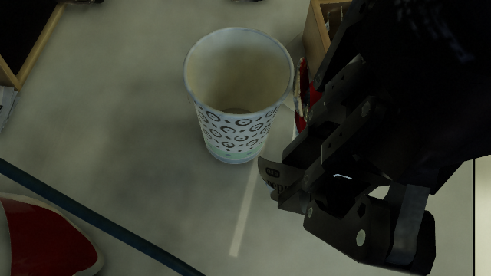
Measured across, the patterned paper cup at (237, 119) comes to 8.3 cm.
